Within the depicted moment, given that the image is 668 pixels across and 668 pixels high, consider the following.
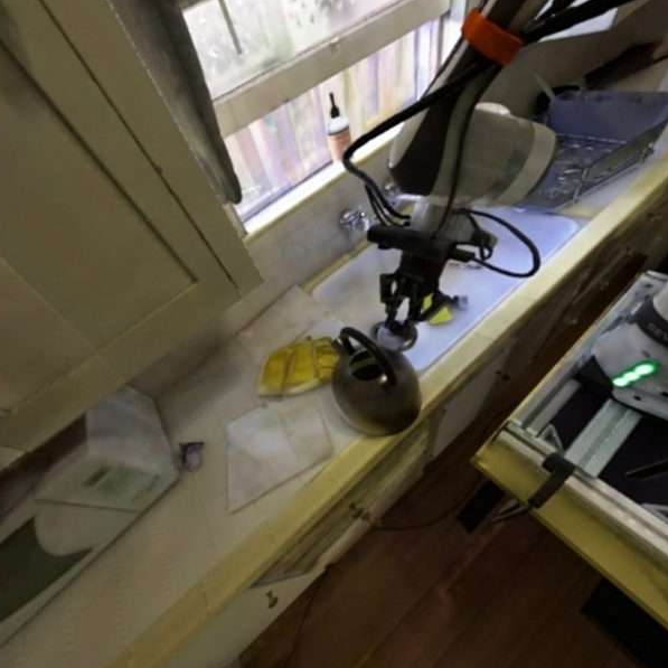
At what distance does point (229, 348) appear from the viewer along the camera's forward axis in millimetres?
834

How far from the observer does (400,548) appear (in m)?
1.236

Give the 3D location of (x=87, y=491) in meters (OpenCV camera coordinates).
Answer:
(-0.475, 0.293, 0.440)

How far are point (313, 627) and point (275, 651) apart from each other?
176 mm

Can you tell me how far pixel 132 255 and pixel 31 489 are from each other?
459 millimetres

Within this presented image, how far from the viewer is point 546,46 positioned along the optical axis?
3.601ft

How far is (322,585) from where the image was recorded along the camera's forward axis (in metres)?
1.196

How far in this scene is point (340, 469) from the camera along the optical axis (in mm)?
576

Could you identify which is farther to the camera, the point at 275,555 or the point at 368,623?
the point at 368,623

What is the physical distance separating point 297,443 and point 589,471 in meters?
0.496

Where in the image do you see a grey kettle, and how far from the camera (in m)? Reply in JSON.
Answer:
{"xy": [392, 392], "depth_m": 0.526}

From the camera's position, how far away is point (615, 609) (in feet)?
3.061

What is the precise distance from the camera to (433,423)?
2.787 feet

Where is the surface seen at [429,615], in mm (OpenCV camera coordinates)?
(311, 1030, 1121)

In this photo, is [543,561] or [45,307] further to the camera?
[543,561]

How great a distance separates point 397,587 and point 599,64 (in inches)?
99.24

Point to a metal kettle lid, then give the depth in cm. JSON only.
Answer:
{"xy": [387, 338], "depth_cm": 54.9}

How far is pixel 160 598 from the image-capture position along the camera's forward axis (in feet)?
1.638

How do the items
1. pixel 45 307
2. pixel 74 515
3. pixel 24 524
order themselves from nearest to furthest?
pixel 45 307 → pixel 24 524 → pixel 74 515
